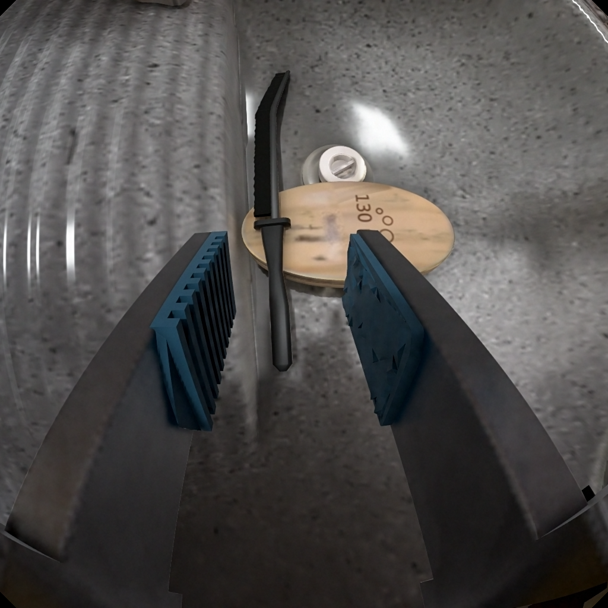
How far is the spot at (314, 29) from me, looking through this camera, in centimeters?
~16.6 cm
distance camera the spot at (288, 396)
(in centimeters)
~17.9 cm
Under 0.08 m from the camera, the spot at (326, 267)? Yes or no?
No
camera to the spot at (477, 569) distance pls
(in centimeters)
~1.7 cm
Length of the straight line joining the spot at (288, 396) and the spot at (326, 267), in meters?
~0.085 m
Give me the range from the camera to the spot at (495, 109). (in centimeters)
~16.0 cm
